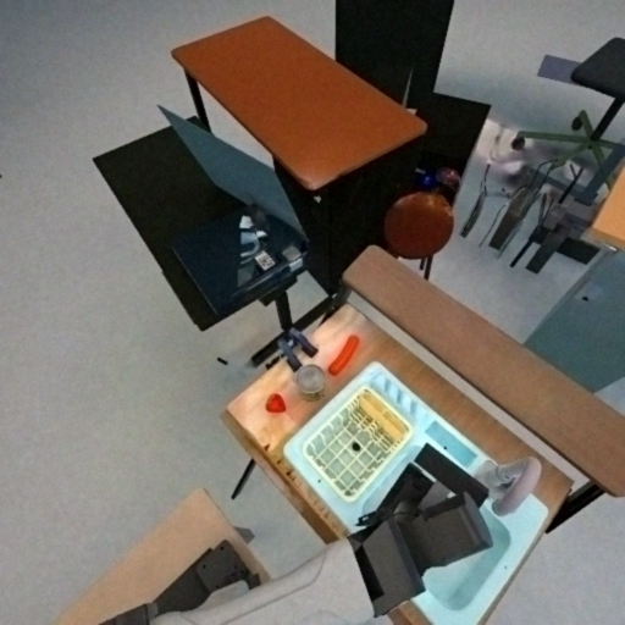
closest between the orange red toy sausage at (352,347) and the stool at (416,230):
orange red toy sausage
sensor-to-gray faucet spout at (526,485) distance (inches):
19
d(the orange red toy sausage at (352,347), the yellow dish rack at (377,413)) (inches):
7
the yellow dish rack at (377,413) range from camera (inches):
29
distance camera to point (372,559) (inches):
14
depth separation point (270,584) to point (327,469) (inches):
16
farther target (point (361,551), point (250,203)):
point (250,203)
